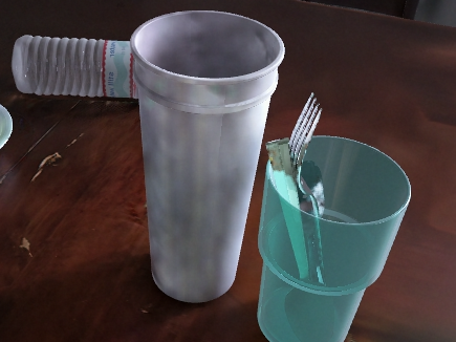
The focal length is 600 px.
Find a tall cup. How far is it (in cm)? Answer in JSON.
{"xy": [188, 118], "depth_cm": 34.7}
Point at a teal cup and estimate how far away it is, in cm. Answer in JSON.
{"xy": [302, 254], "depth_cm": 35.7}
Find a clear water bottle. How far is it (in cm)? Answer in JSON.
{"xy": [70, 76], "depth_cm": 64.7}
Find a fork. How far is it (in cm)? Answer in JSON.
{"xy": [298, 153], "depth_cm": 35.6}
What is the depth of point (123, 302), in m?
0.464
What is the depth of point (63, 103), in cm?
67.7
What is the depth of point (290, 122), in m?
0.663
